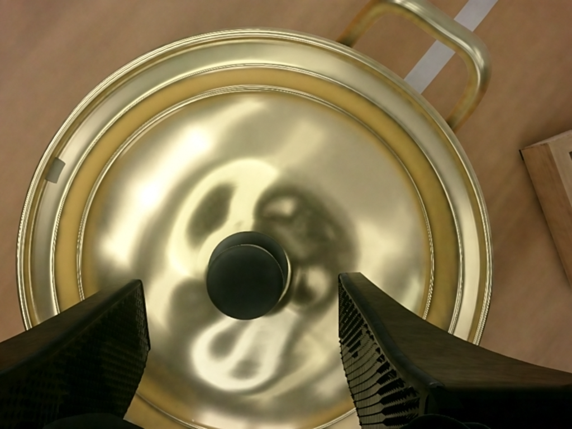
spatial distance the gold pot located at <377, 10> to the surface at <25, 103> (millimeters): 188
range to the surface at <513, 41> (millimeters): 224
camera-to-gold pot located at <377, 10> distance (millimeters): 141
